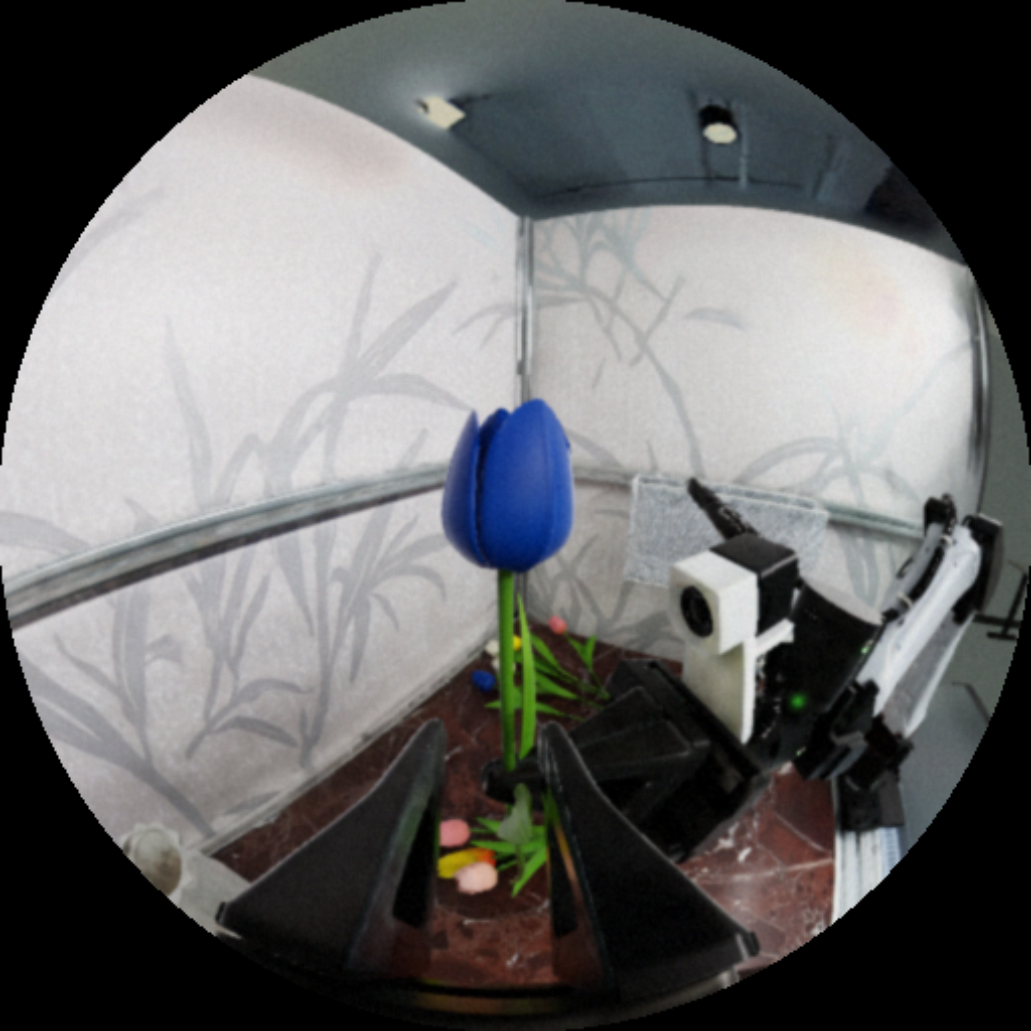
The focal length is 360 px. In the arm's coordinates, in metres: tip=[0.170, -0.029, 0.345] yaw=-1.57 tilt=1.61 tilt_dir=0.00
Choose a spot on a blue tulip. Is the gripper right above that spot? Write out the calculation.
Blue tulip: at (514, 478)
Going straight down, the gripper lands at: (500, 921)
Offset right in the picture ≈ 0.005 m
Offset up in the picture ≈ 0.010 m
Picture right, in the arm's axes = (cos(yaw), sin(yaw)) = (cos(-1.57), sin(-1.57)) = (0.001, -1.000)
Picture up, in the arm's axes = (-sin(yaw), cos(yaw)) = (1.000, 0.001)
Move = offset right · picture right + offset up · picture up = 0.005 · (0.001, -1.000) + 0.010 · (1.000, 0.001) = (0.010, -0.005) m
Goal = tip + move = (0.170, -0.029) + (0.010, -0.005) = (0.180, -0.034) m
Length of the move = √(0.010² + (-0.005)²) = 0.011 m
Lined up (within 0.02 m)? 0.011 < 0.02, so yes
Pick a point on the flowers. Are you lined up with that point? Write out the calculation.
Flowers: at (478, 874)
Going straight down, the gripper lands at: (500, 921)
Offset right in the picture ≈ -0.020 m
Offset up in the picture ≈ 0.040 m
Picture right, in the arm's axes = (cos(yaw), sin(yaw)) = (cos(-1.57), sin(-1.57)) = (0.001, -1.000)
Picture up, in the arm's axes = (-sin(yaw), cos(yaw)) = (1.000, 0.001)
Move = offset right · picture right + offset up · picture up = -0.020 · (0.001, -1.000) + 0.040 · (1.000, 0.001) = (0.040, 0.020) m
Goal = tip + move = (0.170, -0.029) + (0.040, 0.020) = (0.210, -0.009) m
Length of the move = √(0.040² + 0.020²) = 0.045 m
Lined up (within 0.02 m)? 0.045 ≥ 0.02, so no
